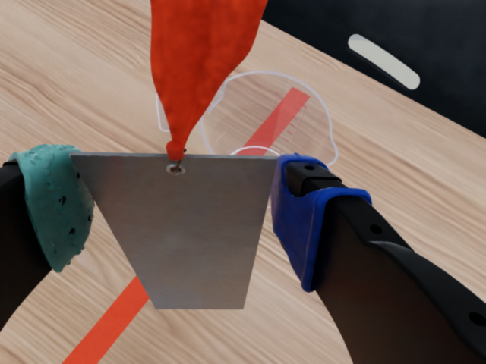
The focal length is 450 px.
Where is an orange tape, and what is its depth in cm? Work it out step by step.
Location: (128, 308)
Edges: (99, 320), (119, 336)
Apparent size = sqrt((119 - 99)^2 + (336 - 320)^2) = 26 px
Physical size ≈ 1.9 cm
Distance = focal length * physical size / apparent size = 450 * 1.9 / 26 = 32.9 cm
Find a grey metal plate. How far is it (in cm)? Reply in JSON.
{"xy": [210, 232], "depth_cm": 13.1}
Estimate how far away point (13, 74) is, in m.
0.43
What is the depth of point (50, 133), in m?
0.40
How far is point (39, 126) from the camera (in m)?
0.41
